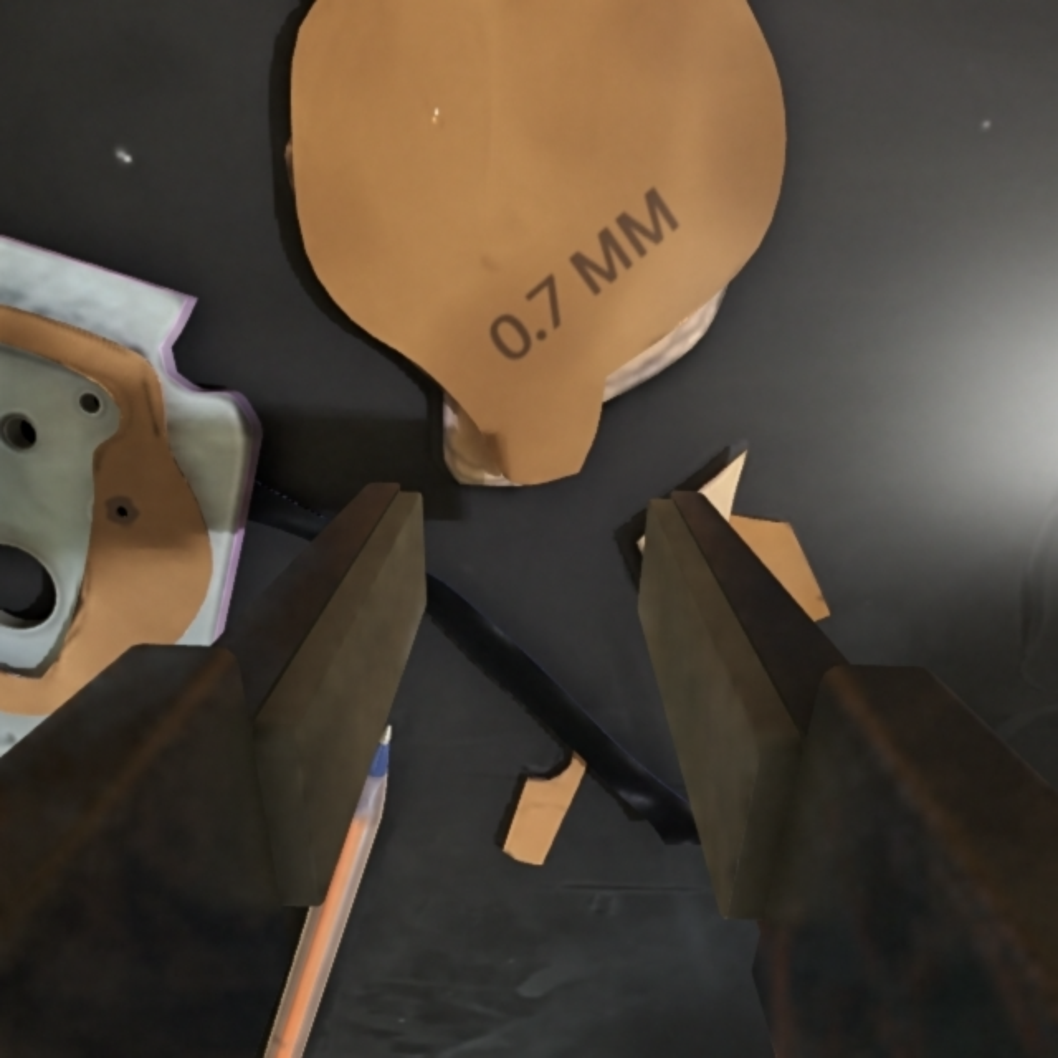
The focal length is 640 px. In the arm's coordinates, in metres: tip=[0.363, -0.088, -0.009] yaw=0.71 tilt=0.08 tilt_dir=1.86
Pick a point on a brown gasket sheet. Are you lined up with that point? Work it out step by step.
Brown gasket sheet: at (453, 187)
Going straight down, the gripper lands at: (529, 494)
Error right in the picture: about -0.014 m
Error up in the picture: about 0.050 m
Picture right, in the arm's axes = (cos(yaw), sin(yaw)) = (cos(0.71), sin(0.71)) = (0.758, 0.652)
Picture up, in the arm's axes = (-sin(yaw), cos(yaw)) = (-0.652, 0.758)
Move = error right * picture right + error up * picture up = -0.014 * (0.758, 0.652) + 0.050 * (-0.652, 0.758) = (-0.043, 0.029) m
Goal = tip + move = (0.363, -0.088) + (-0.043, 0.029) = (0.320, -0.059) m
Length of the move = sqrt((-0.043)^2 + 0.029^2) = 0.052 m
Lined up (within 0.02 m)? 0.052 >= 0.02, so no
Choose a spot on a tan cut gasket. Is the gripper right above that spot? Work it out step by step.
Tan cut gasket: at (131, 597)
Going straight down, the gripper lands at: (529, 494)
Error right in the picture: about -0.072 m
Error up in the picture: about -0.019 m
Picture right, in the arm's axes = (cos(yaw), sin(yaw)) = (cos(0.71), sin(0.71)) = (0.758, 0.652)
Picture up, in the arm's axes = (-sin(yaw), cos(yaw)) = (-0.652, 0.758)
Move = error right * picture right + error up * picture up = -0.072 * (0.758, 0.652) + (-0.019) * (-0.652, 0.758) = (-0.042, -0.061) m
Goal = tip + move = (0.363, -0.088) + (-0.042, -0.061) = (0.321, -0.149) m
Length of the move = sqrt((-0.042)^2 + (-0.061)^2) = 0.074 m
Lined up (within 0.02 m)? 0.074 >= 0.02, so no
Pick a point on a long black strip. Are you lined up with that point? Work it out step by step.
Long black strip: at (660, 799)
Going straight down, the gripper lands at: (529, 494)
Error right in the picture: about 0.028 m
Error up in the picture: about -0.064 m
Picture right, in the arm's axes = (cos(yaw), sin(yaw)) = (cos(0.71), sin(0.71)) = (0.758, 0.652)
Picture up, in the arm's axes = (-sin(yaw), cos(yaw)) = (-0.652, 0.758)
Move = error right * picture right + error up * picture up = 0.028 * (0.758, 0.652) + (-0.064) * (-0.652, 0.758) = (0.063, -0.030) m
Goal = tip + move = (0.363, -0.088) + (0.063, -0.030) = (0.426, -0.118) m
Length of the move = sqrt(0.063^2 + (-0.030)^2) = 0.070 m
Lined up (within 0.02 m)? 0.070 >= 0.02, so no
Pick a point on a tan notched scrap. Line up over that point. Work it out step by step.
Tan notched scrap: at (543, 800)
Going straight down, the gripper lands at: (529, 494)
Error right in the picture: about 0.004 m
Error up in the picture: about -0.068 m
Picture right, in the arm's axes = (cos(yaw), sin(yaw)) = (cos(0.71), sin(0.71)) = (0.758, 0.652)
Picture up, in the arm's axes = (-sin(yaw), cos(yaw)) = (-0.652, 0.758)
Move = error right * picture right + error up * picture up = 0.004 * (0.758, 0.652) + (-0.068) * (-0.652, 0.758) = (0.047, -0.049) m
Goal = tip + move = (0.363, -0.088) + (0.047, -0.049) = (0.410, -0.137) m
Length of the move = sqrt(0.047^2 + (-0.049)^2) = 0.068 m
Lined up before moving (within 0.02 m)? 0.068 >= 0.02, so no
